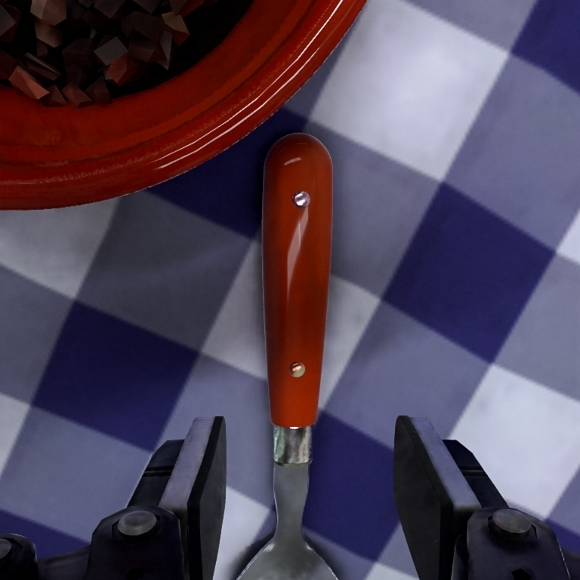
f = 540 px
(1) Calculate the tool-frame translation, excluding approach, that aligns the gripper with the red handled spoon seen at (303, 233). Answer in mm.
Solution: left 1 millimeter and up 47 millimeters
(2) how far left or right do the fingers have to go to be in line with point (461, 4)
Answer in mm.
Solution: right 43 millimeters
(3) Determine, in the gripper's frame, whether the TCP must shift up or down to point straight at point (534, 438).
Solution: down
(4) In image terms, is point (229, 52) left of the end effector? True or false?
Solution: true
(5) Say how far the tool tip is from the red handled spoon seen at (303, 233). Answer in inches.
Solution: about 2.4 inches
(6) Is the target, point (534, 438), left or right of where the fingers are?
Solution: right
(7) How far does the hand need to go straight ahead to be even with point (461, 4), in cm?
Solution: about 5.1 centimeters
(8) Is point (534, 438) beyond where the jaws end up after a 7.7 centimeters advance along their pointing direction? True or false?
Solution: false
